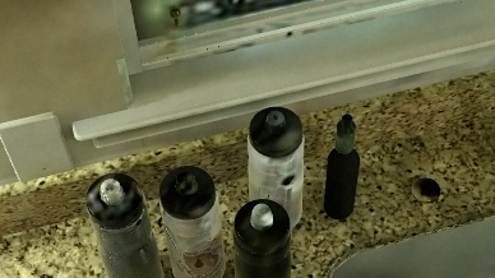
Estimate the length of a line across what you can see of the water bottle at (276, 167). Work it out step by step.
Actual span ~ 7.0 cm
Edge pixels: (248, 166), (303, 168)
Apparent span = sqrt((303 - 248)**2 + (168 - 166)**2) = 55 px
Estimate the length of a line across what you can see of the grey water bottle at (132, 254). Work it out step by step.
Actual span ~ 7.0 cm
Edge pixels: (103, 263), (157, 247)
Apparent span = sqrt((157 - 103)**2 + (263 - 247)**2) = 56 px
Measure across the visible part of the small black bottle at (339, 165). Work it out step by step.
Actual span ~ 4.3 cm
Edge pixels: (326, 165), (359, 167)
Apparent span = sqrt((359 - 326)**2 + (167 - 165)**2) = 33 px
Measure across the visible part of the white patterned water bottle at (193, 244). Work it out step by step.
Actual span ~ 7.1 cm
Edge pixels: (167, 248), (223, 240)
Apparent span = sqrt((223 - 167)**2 + (248 - 240)**2) = 57 px
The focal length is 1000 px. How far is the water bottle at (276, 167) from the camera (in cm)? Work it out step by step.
Depth = focal length * actual span / apparent span = 1000 * 7.0 / 55 = 127.3 cm
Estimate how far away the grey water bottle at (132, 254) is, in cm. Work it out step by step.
Depth = focal length * actual span / apparent span = 1000 * 7.0 / 56 = 125.0 cm
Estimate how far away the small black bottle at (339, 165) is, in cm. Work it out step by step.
Depth = focal length * actual span / apparent span = 1000 * 4.3 / 33 = 130.3 cm
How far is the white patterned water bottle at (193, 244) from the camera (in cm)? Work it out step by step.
Depth = focal length * actual span / apparent span = 1000 * 7.1 / 57 = 124.6 cm
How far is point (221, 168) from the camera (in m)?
1.400
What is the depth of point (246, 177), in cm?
143.8
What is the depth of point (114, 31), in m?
1.128
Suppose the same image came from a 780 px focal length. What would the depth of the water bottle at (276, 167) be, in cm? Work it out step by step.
Depth = focal length * actual span / apparent span = 780 * 7.0 / 55 = 99.3 cm
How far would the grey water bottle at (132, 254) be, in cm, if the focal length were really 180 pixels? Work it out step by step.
Depth = focal length * actual span / apparent span = 180 * 7.0 / 56 = 22.5 cm
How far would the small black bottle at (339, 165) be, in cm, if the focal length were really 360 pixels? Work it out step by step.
Depth = focal length * actual span / apparent span = 360 * 4.3 / 33 = 46.9 cm
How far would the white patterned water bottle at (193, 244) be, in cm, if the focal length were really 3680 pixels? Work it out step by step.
Depth = focal length * actual span / apparent span = 3680 * 7.1 / 57 = 458.4 cm
